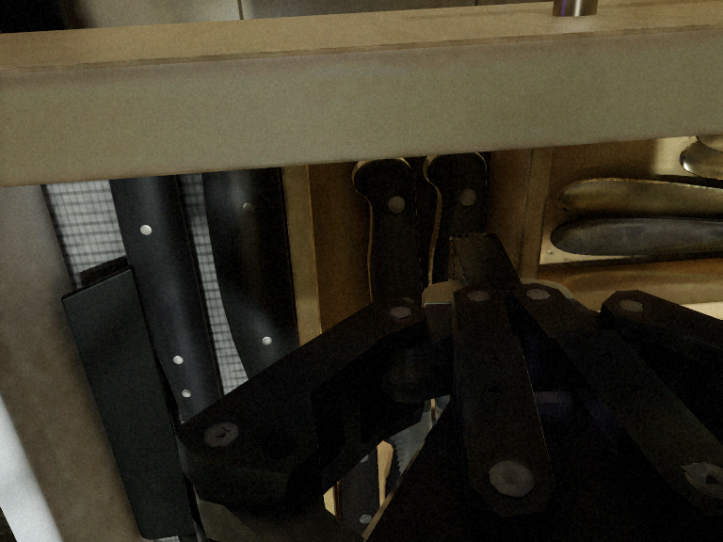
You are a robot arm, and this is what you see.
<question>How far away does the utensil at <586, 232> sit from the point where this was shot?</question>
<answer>The camera is 20.1 cm from the utensil at <586, 232>.</answer>
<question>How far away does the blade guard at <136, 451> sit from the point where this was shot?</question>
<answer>The camera is 23.6 cm from the blade guard at <136, 451>.</answer>
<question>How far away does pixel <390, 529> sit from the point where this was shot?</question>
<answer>The camera is 7.7 cm from pixel <390, 529>.</answer>
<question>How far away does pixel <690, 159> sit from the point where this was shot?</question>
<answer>The camera is 19.4 cm from pixel <690, 159>.</answer>
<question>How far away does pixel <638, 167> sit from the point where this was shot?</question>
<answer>The camera is 19.6 cm from pixel <638, 167>.</answer>
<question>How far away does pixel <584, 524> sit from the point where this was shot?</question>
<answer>The camera is 7.4 cm from pixel <584, 524>.</answer>
